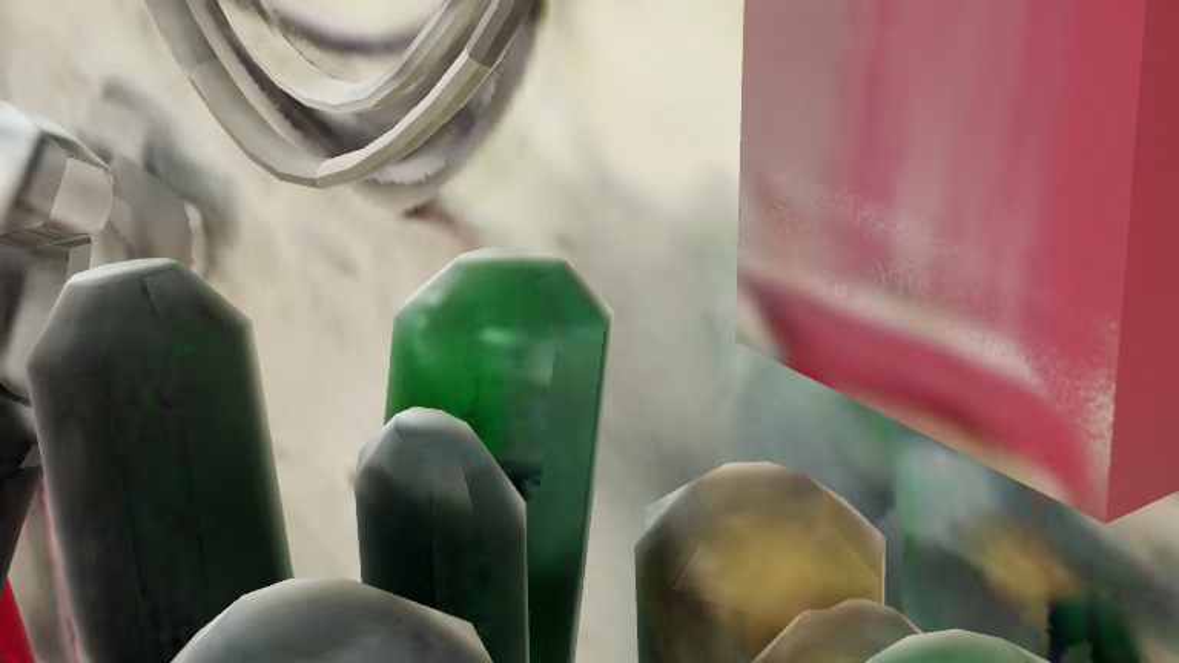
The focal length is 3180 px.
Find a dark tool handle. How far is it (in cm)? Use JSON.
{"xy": [149, 339], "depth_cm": 40.5}
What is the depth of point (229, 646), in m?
0.34
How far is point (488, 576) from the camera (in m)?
0.38
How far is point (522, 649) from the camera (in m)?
0.39
